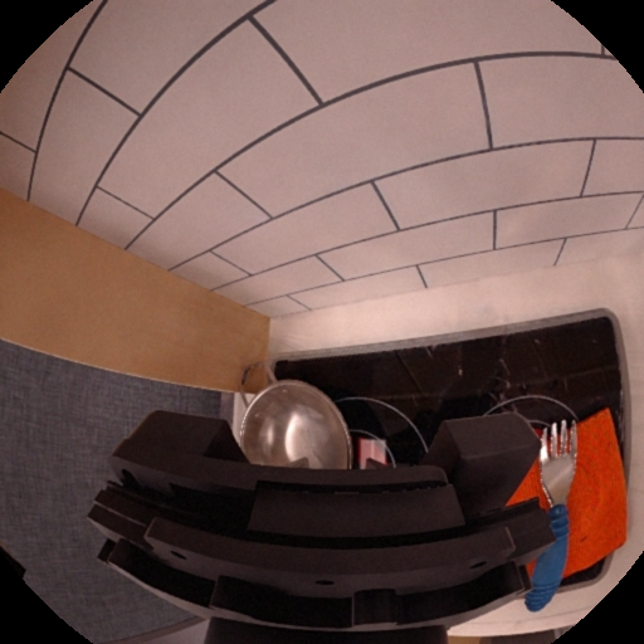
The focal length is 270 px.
### Which of point column 486, row 130 and the orange cloth at pixel column 593, row 444 is at the front, depth-wise?
point column 486, row 130

### Which of point column 232, row 284 and point column 399, row 239 is at the front, depth-wise?
point column 399, row 239

### Which of point column 337, row 227 and point column 294, row 415 is at the front, depth-wise?
point column 337, row 227

